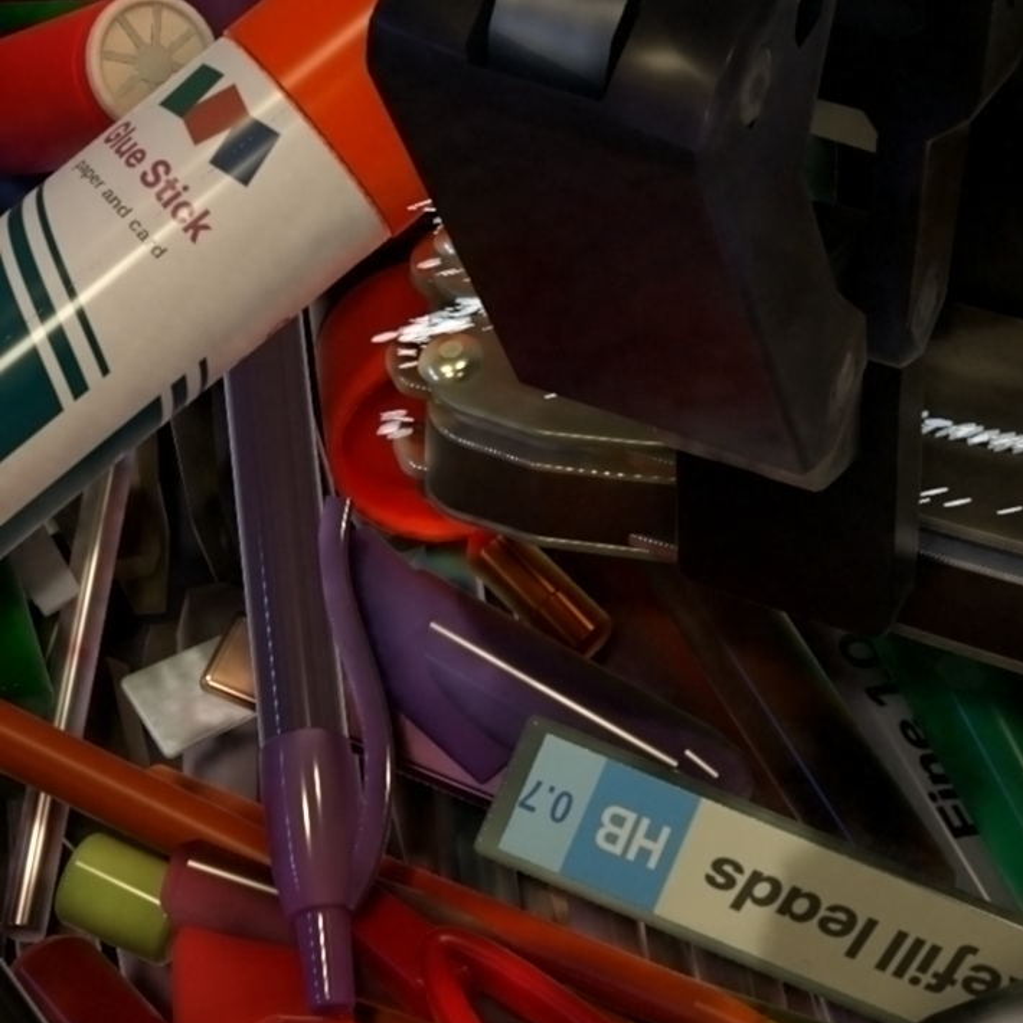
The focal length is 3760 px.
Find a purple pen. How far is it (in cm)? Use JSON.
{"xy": [287, 610], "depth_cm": 38.9}
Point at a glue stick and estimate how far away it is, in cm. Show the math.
Location: (198, 183)
Edge pixels: (32, 191), (199, 394)
Size in pixels = √((199 - 32)² + (394 - 191)²) = 263 px
Actual size ≈ 2.7 cm
Depth = focal length · actual size / size in pixels = 3760 · 2.7 / 263 = 38.6 cm
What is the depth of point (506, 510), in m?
0.370
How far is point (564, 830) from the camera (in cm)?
38.3
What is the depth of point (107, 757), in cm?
39.0
